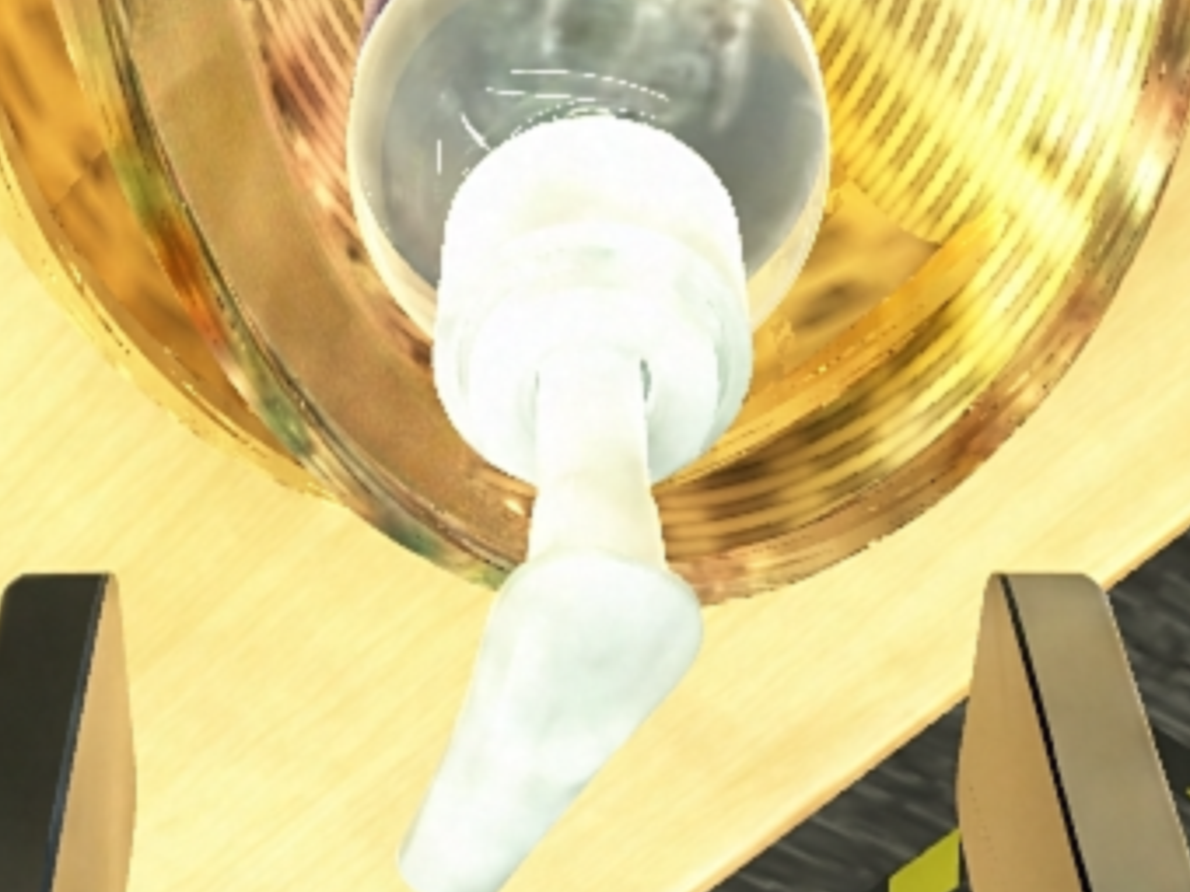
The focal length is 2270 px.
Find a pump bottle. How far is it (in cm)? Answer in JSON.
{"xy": [558, 190], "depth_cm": 18.8}
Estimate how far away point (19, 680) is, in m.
0.13
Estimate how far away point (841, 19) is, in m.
0.35
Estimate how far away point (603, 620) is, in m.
0.16
